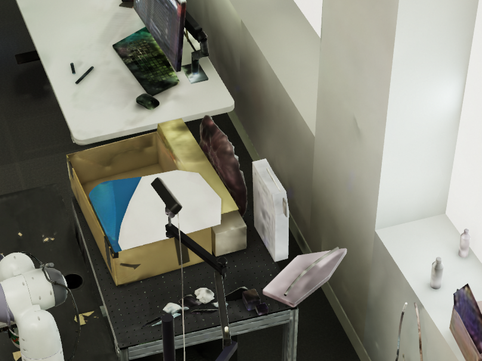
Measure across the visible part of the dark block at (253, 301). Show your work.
Real span ≈ 9.2 cm
Endpoints: (247, 290), (260, 314)
Span in pixels = √((260 - 247)² + (314 - 290)²) = 27 px
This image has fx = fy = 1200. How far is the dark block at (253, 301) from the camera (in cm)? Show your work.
Distance from the camera = focal length × real span / span in pixels = 1200 × 9.2 / 27 = 408.9 cm
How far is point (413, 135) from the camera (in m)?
4.110
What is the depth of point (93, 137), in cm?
477.8
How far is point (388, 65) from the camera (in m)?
3.907
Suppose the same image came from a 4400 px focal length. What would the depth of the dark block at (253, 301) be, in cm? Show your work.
Distance from the camera = focal length × real span / span in pixels = 4400 × 9.2 / 27 = 1499.3 cm
